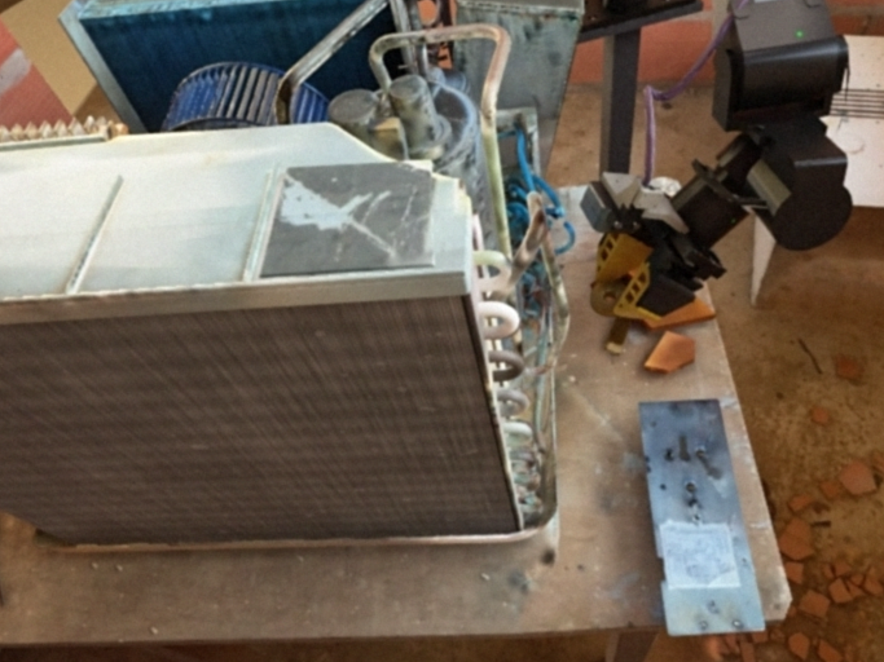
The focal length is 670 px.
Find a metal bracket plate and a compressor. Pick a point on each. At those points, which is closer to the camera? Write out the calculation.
Metal bracket plate: pixel (680, 449), depth: about 56.4 cm
Compressor: pixel (412, 127), depth: about 43.4 cm
Comparison: 43.4 < 56.4
Closer to the camera: compressor
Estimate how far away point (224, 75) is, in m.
0.586
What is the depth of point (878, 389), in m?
1.364
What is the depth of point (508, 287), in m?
0.322
